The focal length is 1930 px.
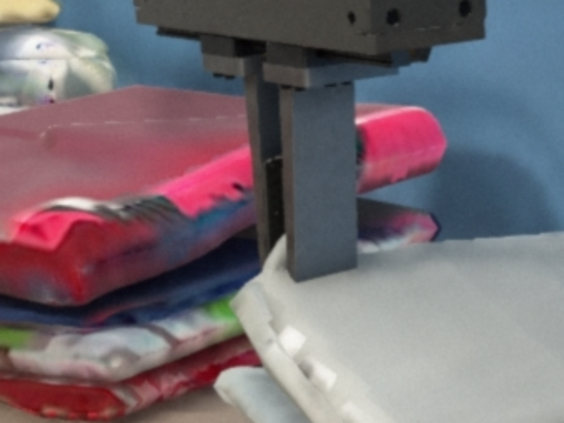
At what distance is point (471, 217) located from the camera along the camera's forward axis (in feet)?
3.15

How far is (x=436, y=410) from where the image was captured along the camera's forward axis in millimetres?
606

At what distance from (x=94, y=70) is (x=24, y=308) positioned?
0.31 m

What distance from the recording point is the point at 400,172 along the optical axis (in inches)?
34.34

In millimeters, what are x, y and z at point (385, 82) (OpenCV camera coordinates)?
(52, -65, 978)

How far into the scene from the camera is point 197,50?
105.9 centimetres

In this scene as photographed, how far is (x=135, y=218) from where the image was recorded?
755 mm

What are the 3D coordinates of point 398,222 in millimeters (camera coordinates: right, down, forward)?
(53, 5, 886)

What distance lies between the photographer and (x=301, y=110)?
0.65 m

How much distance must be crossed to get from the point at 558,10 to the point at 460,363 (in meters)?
0.32

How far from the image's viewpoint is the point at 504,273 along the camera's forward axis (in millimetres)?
683

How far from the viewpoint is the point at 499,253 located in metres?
0.69
